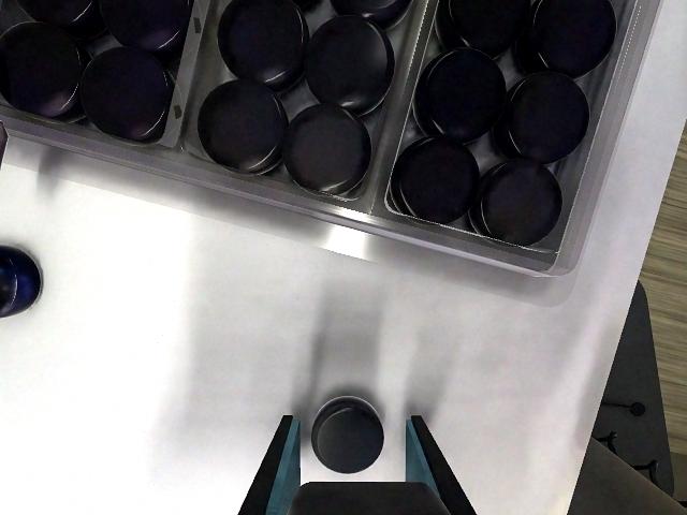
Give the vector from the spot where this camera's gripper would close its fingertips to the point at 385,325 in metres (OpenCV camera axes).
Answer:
(0.016, -0.050, 0.010)

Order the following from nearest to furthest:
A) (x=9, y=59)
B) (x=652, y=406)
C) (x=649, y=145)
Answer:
(x=9, y=59) < (x=649, y=145) < (x=652, y=406)

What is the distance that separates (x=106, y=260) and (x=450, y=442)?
17.7cm

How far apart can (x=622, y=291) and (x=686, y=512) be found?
388mm

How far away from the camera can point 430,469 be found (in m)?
0.084

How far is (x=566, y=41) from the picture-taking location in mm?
89

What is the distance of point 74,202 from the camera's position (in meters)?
0.115

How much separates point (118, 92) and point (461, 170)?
0.120 metres

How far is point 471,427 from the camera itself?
0.122m

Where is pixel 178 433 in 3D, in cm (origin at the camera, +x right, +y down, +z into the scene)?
(-7.6, 8.1, 12.1)

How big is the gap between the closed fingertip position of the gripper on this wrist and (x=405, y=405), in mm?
30

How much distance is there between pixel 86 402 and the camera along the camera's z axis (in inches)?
4.71

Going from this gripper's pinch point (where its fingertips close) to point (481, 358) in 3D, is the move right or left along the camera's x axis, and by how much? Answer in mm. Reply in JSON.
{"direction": "right", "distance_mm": 60}

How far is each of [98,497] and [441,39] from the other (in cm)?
24.3

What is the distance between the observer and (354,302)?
4.66 inches

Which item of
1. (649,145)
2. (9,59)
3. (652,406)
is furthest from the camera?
(652,406)

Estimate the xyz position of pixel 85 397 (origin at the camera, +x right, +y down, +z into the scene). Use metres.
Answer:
(-0.118, 0.064, 0.119)

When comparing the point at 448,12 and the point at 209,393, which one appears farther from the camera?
the point at 209,393

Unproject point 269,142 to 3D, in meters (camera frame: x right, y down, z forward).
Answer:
(-0.025, -0.040, 0.090)

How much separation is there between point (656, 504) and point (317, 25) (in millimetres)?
529

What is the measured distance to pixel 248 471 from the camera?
12.2 cm

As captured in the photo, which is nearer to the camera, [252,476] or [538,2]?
[538,2]

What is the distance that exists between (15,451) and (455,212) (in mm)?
219

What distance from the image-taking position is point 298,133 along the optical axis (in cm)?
9.0

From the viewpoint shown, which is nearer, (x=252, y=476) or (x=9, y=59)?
(x=9, y=59)

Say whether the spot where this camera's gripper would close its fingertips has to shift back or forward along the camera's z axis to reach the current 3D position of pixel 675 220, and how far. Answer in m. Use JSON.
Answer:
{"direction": "forward", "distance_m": 0.824}

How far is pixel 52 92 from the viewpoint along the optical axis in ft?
0.291
